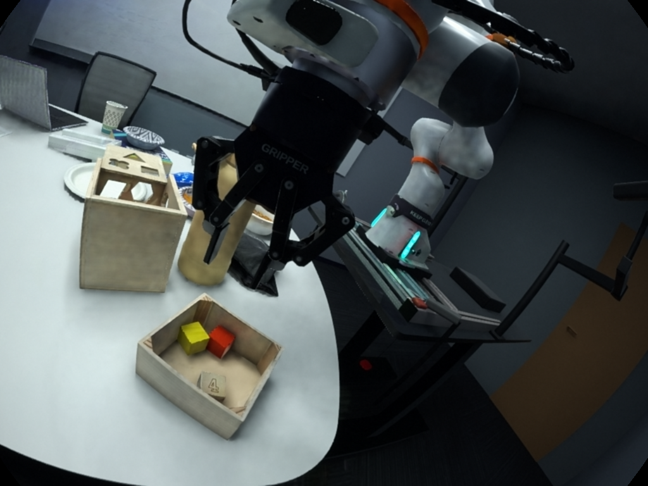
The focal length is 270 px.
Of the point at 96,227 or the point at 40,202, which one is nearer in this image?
the point at 96,227

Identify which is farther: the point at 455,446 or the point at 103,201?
the point at 455,446

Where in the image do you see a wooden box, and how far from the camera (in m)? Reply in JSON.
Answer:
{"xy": [242, 387], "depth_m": 0.298}

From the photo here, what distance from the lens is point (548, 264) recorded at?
2.188ft

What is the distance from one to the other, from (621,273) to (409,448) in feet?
4.59

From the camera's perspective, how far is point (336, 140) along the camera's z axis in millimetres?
163

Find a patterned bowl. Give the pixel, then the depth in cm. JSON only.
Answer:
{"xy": [143, 143], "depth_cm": 64.6}

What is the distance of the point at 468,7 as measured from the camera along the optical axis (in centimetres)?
9.1

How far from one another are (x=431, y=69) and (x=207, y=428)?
42.2 cm

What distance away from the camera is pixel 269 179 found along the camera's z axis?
189 mm

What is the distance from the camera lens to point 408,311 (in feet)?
1.66

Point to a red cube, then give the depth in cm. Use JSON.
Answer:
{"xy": [222, 341], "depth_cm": 31.5}

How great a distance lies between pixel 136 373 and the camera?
0.745ft

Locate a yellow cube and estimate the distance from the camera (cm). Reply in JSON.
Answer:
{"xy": [189, 343], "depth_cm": 28.4}

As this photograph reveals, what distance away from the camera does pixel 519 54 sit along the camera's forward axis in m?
0.17

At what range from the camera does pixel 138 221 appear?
274 mm

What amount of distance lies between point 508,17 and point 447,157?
0.38 metres

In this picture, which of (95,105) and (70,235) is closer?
(70,235)

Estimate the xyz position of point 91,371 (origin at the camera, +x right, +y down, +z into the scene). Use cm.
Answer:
(-25.3, 14.0, 18.9)

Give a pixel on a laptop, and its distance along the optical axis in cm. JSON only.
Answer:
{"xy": [54, 121], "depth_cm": 51.5}

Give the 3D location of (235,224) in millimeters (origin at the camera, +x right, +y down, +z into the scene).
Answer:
(-136, -29, 395)

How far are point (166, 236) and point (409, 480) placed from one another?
4.888 feet

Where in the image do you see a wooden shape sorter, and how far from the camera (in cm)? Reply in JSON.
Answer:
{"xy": [152, 231], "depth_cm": 29.6}
